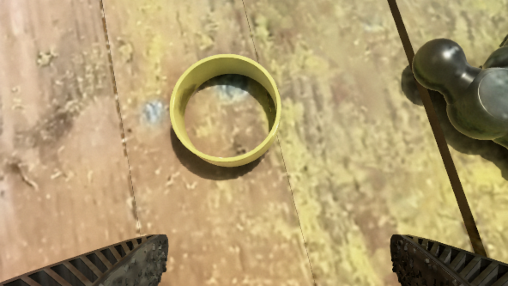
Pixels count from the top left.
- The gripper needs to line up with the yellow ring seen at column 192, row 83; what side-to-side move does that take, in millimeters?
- Left 42 mm.
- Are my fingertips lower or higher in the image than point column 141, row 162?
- Lower.
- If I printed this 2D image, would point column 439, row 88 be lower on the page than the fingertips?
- No.
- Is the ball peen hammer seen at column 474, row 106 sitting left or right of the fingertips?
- Right.
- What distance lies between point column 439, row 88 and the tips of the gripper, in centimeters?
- 11.0 cm.
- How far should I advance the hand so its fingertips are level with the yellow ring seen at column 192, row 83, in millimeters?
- 73 mm.
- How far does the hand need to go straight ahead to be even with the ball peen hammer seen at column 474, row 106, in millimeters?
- 52 mm.
